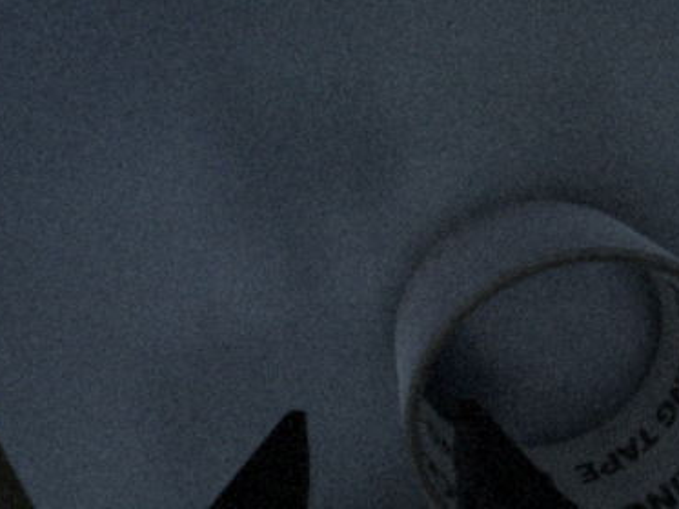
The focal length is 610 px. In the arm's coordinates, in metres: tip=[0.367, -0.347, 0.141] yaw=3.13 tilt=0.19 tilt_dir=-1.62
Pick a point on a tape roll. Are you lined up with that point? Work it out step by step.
Tape roll: pixel (619, 462)
Where the gripper would land: (376, 292)
Offset right in the picture ≈ 0.068 m
Offset up in the picture ≈ -0.046 m
Picture right, in the arm's axes = (cos(yaw), sin(yaw)) = (cos(3.13), sin(3.13)) = (-1.000, 0.012)
Picture up, in the arm's axes = (-sin(yaw), cos(yaw)) = (-0.012, -1.000)
Move = offset right × picture right + offset up × picture up = 0.068 × (-1.000, 0.012) + (-0.046) × (-0.012, -1.000) = (-0.067, 0.047) m
New position = tip + move = (0.367, -0.347) + (-0.067, 0.047) = (0.300, -0.300) m
Length of the move = √((-0.067)² + 0.047²) = 0.082 m
Lined up (within 0.02 m)? 0.082 ≥ 0.02, so no
